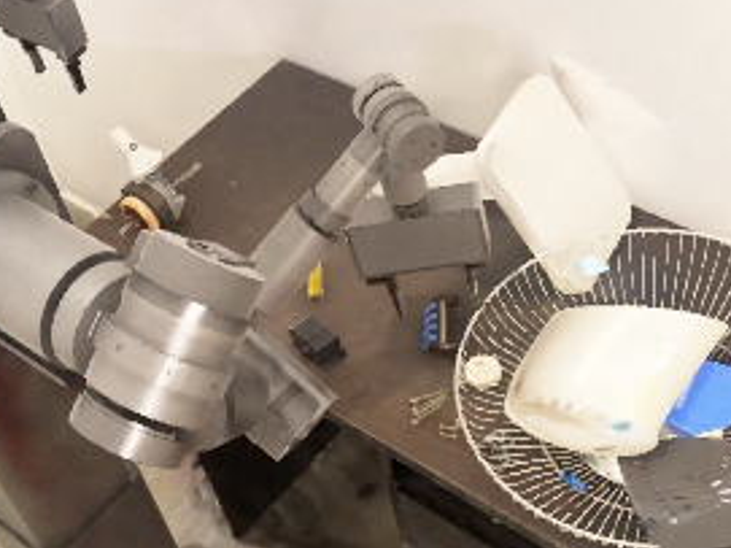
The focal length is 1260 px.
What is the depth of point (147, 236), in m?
0.975
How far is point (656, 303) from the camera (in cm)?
150.5
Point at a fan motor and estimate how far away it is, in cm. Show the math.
Location: (157, 201)
Edge pixels: (123, 234), (155, 151)
Size in the image = √((155 − 123)² + (234 − 151)²) = 89 px
True size ≈ 11.7 cm
Depth = focal length × true size / size in the image = 1260 × 11.7 / 89 = 165.6 cm
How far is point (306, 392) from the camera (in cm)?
132.5
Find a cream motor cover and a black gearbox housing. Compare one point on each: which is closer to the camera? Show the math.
Cream motor cover: at (600, 387), depth ≈ 132.4 cm
Black gearbox housing: at (308, 330), depth ≈ 151.9 cm
Depths: 132.4 < 151.9
Closer: cream motor cover
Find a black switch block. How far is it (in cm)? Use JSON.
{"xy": [438, 327], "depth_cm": 150.8}
